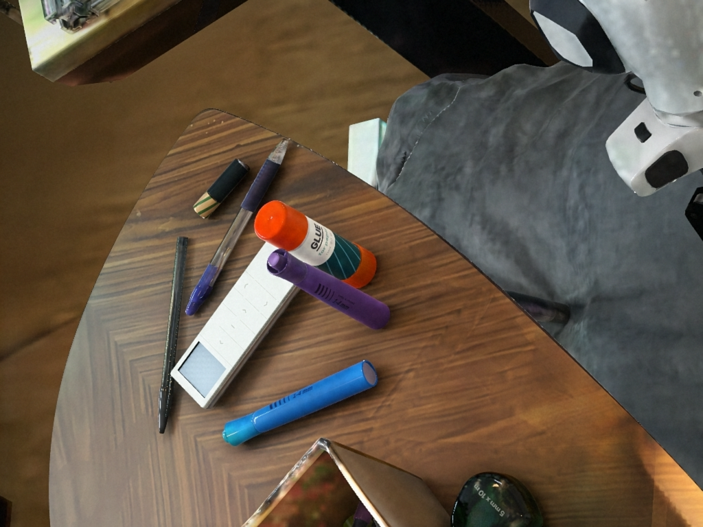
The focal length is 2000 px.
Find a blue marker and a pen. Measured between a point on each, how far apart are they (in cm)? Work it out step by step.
Blue marker: at (323, 390), depth: about 132.7 cm
Pen: at (236, 229), depth: about 142.8 cm
Offset across the image: about 12.6 cm
Depth offset = 142.8 - 132.7 = 10.1 cm
Distance = sqrt(offset across the image^2 + depth offset^2) = sqrt(12.6^2 + 10.1^2) = 16.1 cm
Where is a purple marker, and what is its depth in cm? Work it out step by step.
Position in the image: (315, 278)
Edge pixels: (336, 309), (350, 284)
Size in pixels = sqrt((350 - 336)^2 + (309 - 284)^2) = 29 px
Real size: about 1.8 cm
Distance = focal length * real size / size in pixels = 2000 * 1.8 / 29 = 124.1 cm
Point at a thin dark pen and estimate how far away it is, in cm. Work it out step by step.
Position in the image: (177, 297)
Edge pixels: (166, 387), (183, 236)
Size in pixels = sqrt((183 - 166)^2 + (387 - 236)^2) = 152 px
Real size: about 11.4 cm
Distance = focal length * real size / size in pixels = 2000 * 11.4 / 152 = 150.0 cm
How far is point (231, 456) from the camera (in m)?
1.378
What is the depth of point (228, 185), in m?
1.444
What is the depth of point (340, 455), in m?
1.193
